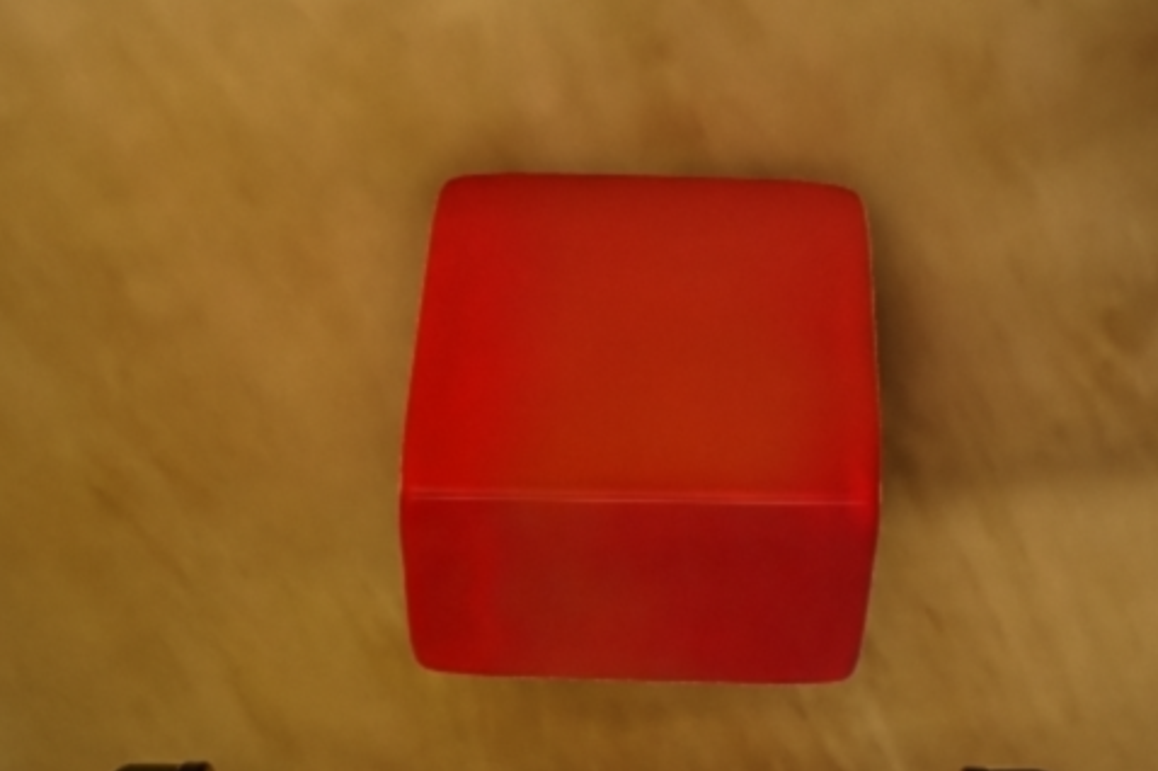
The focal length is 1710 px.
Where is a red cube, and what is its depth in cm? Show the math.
Pixel: (602, 413)
Endpoints: (634, 681), (648, 174)
Apparent size = sqrt((648 - 634)**2 + (681 - 174)**2) = 507 px
Real size ~ 4.6 cm
Distance = focal length * real size / apparent size = 1710 * 4.6 / 507 = 15.5 cm
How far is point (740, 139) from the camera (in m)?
0.157
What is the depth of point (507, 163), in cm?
15.9
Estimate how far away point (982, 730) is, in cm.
20.6
